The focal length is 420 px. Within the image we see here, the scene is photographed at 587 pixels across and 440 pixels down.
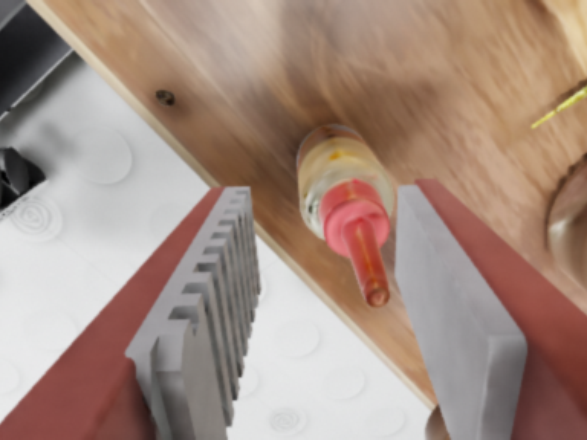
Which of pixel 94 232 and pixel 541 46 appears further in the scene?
pixel 94 232

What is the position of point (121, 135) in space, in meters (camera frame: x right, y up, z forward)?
(-0.268, 0.133, 0.677)

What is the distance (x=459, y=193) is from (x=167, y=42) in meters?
0.171

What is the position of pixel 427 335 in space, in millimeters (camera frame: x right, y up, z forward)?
(17, -15, 53)

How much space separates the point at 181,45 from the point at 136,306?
186 millimetres

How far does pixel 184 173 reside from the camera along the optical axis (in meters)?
0.704

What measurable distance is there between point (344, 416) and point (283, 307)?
334 mm

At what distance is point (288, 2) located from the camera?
0.192 m

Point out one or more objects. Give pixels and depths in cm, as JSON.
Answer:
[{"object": "glue bottle", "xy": [343, 156], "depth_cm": 16.4}]

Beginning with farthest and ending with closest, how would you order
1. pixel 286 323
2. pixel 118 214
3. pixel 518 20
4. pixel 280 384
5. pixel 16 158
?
1. pixel 280 384
2. pixel 286 323
3. pixel 118 214
4. pixel 16 158
5. pixel 518 20

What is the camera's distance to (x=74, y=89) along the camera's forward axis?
64.8 cm

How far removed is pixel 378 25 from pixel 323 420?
93.4cm

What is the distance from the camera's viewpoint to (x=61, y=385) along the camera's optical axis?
1.22 inches

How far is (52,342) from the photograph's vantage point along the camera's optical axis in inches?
32.77

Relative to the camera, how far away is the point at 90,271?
773 millimetres

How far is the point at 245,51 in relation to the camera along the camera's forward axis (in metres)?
0.200

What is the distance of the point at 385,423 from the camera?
0.962m

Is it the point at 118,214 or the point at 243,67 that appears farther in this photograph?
the point at 118,214
